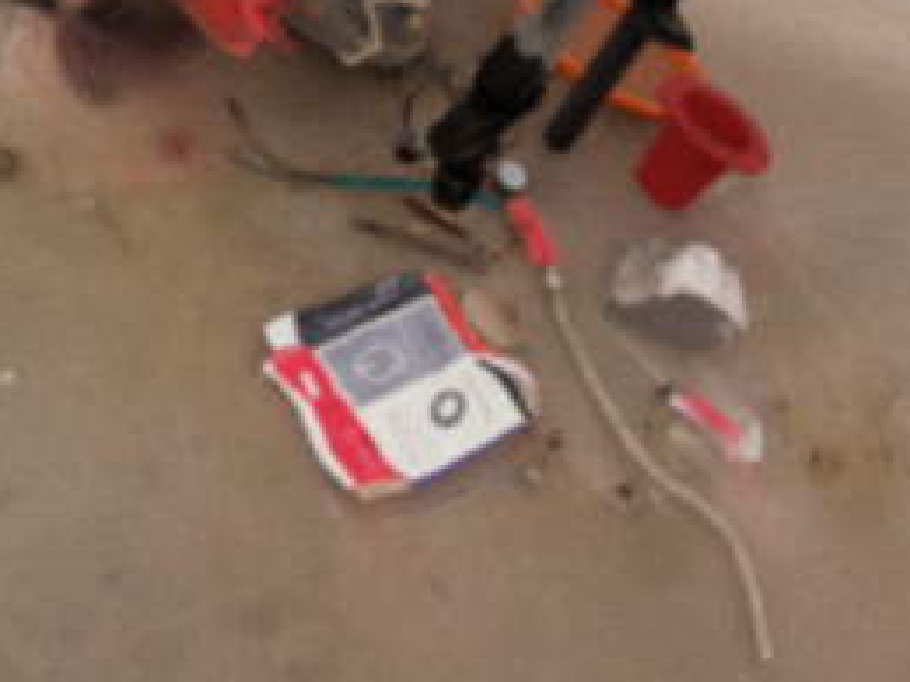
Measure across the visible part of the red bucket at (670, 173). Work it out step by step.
Real span ≈ 21.1 cm
Edges: (654, 135), (765, 166)
Span in the image = sqrt((765 - 654)^2 + (166 - 135)^2) = 115 px
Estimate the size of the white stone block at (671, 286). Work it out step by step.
Real span ≈ 22.6 cm
Edges: (619, 261), (746, 324)
Span in the image = sqrt((746 - 619)^2 + (324 - 261)^2) = 142 px
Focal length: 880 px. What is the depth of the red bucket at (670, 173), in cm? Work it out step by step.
Distance = focal length * real span / span in the image = 880 * 21.1 / 115 = 161.5 cm
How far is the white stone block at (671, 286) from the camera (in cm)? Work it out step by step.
Distance = focal length * real span / span in the image = 880 * 22.6 / 142 = 140.1 cm
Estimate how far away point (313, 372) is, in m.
1.05
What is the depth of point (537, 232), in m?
1.36
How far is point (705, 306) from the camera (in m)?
1.31
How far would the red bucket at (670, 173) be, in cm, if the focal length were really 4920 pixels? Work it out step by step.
Distance = focal length * real span / span in the image = 4920 * 21.1 / 115 = 902.7 cm
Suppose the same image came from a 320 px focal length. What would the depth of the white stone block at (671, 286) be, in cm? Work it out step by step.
Distance = focal length * real span / span in the image = 320 * 22.6 / 142 = 50.9 cm
